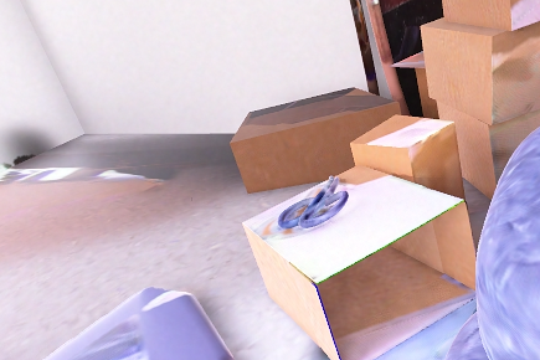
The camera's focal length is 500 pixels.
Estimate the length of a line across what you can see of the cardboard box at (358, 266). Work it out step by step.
True span ≈ 40.5 cm
Edges: (280, 306), (468, 212)
Span in pixels = √((468 - 280)² + (306 - 212)²) = 210 px
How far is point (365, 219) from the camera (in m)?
0.89
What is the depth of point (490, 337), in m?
0.41
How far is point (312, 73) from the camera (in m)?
1.97
